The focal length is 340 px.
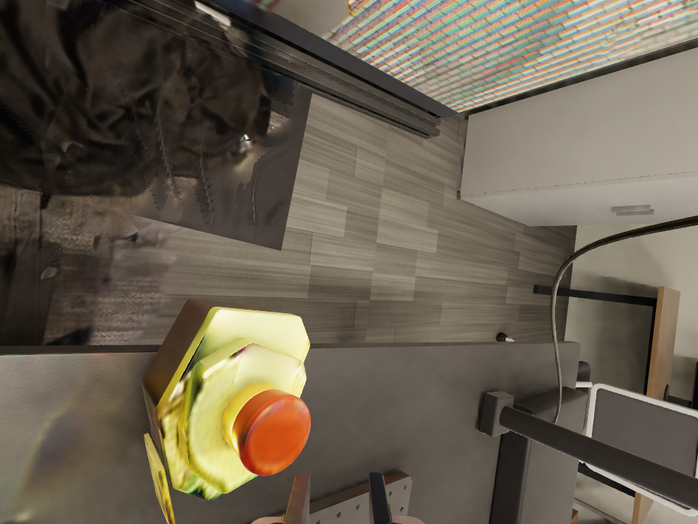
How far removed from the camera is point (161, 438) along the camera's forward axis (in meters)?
0.183

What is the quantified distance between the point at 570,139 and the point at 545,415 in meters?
1.302

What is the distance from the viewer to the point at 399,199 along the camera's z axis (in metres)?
1.580

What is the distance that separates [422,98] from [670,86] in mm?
860

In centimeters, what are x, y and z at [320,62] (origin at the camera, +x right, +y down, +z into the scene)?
(-9.7, -67.3, 116.3)

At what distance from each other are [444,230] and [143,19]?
1.474 m

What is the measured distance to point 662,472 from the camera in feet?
1.271

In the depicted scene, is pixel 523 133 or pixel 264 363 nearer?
pixel 264 363

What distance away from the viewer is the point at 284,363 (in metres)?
0.207

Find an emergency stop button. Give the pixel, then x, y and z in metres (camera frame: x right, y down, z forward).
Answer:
[195, 405], at (-0.080, 0.075, 0.174)

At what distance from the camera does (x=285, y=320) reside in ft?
0.737

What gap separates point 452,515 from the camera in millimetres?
510

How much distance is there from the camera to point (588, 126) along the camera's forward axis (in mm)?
1406

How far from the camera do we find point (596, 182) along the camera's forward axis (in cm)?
136.7

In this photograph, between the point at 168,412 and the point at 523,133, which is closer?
the point at 168,412

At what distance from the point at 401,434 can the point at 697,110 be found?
152.6cm

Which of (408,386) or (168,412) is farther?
(408,386)

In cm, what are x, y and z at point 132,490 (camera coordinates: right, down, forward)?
(-14.8, 15.6, 22.6)
